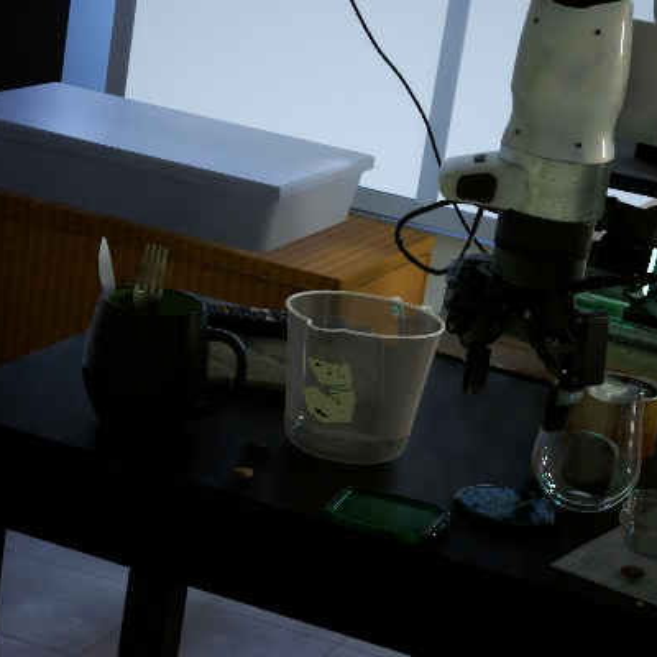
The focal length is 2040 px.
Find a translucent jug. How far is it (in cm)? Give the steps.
Position in the image: (332, 390)
Opposite edges: (285, 376), (426, 378)
Size in the image = sqrt((426 - 285)**2 + (378 - 376)**2) = 141 px
Actual size ~ 11.8 cm
Distance = focal length * actual size / size in the image = 2040 * 11.8 / 141 = 170.7 cm
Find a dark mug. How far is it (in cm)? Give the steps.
Position in the image: (155, 360)
Opposite edges: (83, 353), (248, 370)
Size in the image = sqrt((248 - 83)**2 + (370 - 353)**2) = 166 px
Actual size ~ 13.8 cm
Distance = focal length * actual size / size in the image = 2040 * 13.8 / 166 = 169.6 cm
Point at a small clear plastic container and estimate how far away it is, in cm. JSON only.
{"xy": [652, 532], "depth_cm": 159.2}
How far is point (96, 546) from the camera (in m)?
1.677
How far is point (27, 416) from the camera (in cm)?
170.2
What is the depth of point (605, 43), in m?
1.515
